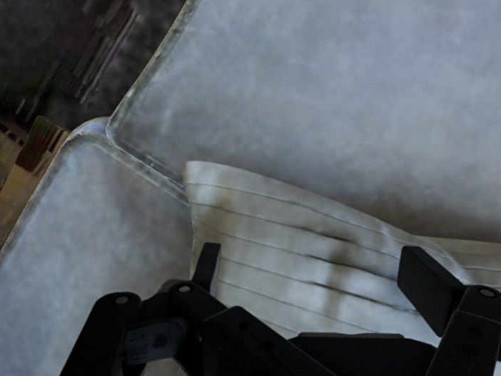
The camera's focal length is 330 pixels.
**Quick check: fingertips to pixel (71, 282), along the approach axis, how far?**
4.2 inches.

**Could you tell me the side and height adjustment to line the gripper up with pixel (472, 24)?**
Approximately 5.3 inches right and 4.9 inches up.

**Give me the fingertip distance to pixel (358, 147).**
It's 5.1 inches.

